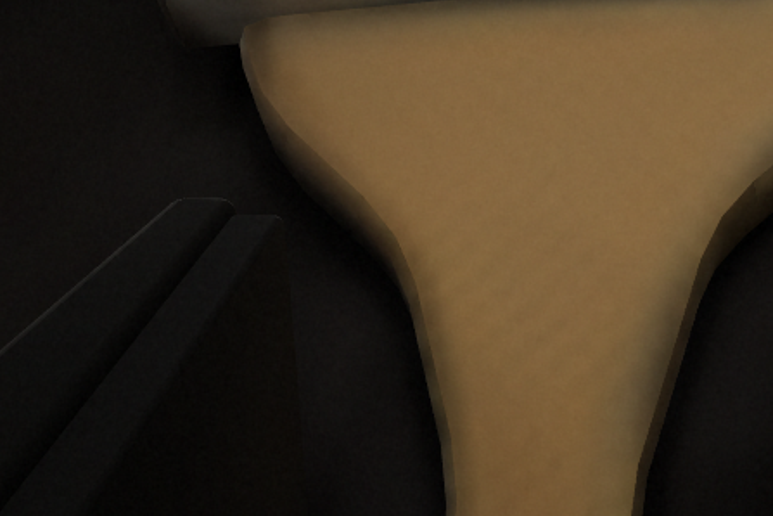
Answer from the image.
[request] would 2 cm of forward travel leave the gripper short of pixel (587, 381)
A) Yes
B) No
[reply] B
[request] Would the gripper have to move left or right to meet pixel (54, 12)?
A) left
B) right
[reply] A
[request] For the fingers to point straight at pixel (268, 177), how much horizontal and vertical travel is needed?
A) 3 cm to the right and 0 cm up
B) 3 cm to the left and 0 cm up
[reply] B
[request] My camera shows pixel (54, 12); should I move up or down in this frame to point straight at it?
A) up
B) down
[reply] A
